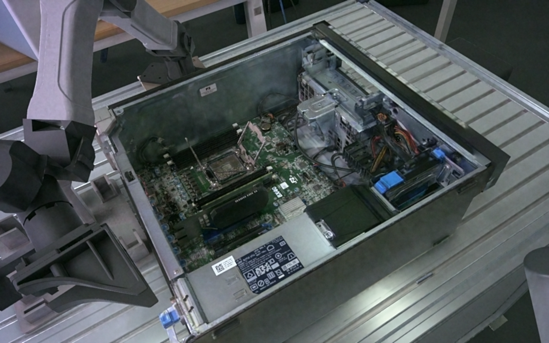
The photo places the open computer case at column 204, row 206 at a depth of 26.2 in.
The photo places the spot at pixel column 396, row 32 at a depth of 40.9 in.
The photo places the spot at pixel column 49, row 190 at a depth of 18.9 in.
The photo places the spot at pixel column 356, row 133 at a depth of 26.8 in.
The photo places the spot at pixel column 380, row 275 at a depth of 23.3 in.
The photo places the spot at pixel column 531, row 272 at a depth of 4.9 in.
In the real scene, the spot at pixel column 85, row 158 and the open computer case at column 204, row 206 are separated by 8.4 in, point to point.
